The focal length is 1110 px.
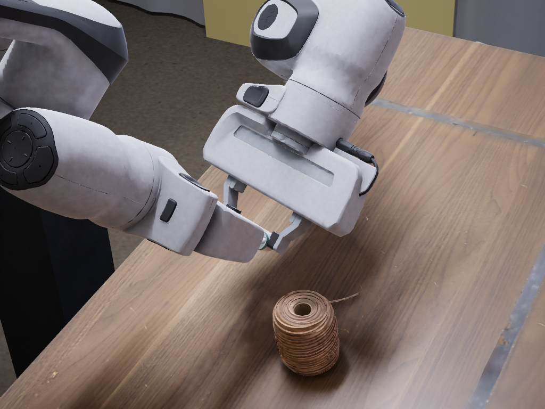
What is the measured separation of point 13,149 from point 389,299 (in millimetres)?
535

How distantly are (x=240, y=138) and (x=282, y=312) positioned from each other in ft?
0.648

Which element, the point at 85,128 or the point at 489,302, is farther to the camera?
the point at 489,302

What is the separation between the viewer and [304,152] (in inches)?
45.93

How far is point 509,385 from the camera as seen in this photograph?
1191 millimetres

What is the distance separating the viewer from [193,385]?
3.975 ft

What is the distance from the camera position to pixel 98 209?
38.49 inches

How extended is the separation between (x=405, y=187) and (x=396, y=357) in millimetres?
305

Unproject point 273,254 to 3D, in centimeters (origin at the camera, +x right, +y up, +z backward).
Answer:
(0.2, -6.2, -137.1)

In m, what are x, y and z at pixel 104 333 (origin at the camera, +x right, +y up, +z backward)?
(-0.193, -0.149, -1.278)

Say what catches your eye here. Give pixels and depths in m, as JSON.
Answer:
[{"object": "brown thread", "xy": [315, 315], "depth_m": 1.169}]

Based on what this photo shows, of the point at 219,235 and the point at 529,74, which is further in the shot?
the point at 529,74

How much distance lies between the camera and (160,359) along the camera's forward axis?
4.078 feet

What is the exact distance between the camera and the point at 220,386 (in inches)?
47.58

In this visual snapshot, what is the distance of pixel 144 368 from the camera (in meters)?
1.233

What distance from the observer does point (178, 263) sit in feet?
4.481

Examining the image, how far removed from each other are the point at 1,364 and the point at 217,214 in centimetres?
154.8

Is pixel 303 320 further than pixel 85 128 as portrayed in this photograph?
Yes
